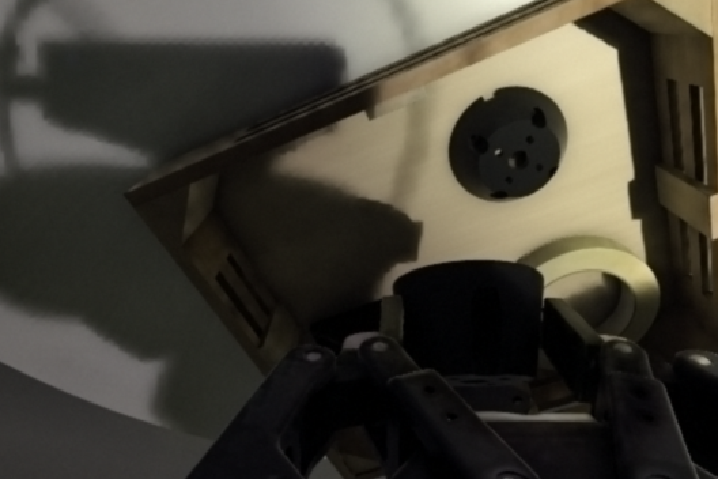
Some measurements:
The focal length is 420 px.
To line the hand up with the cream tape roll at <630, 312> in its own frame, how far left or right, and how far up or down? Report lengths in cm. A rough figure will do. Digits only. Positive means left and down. -14, 6
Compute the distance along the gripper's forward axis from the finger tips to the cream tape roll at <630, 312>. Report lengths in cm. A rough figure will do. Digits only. 12
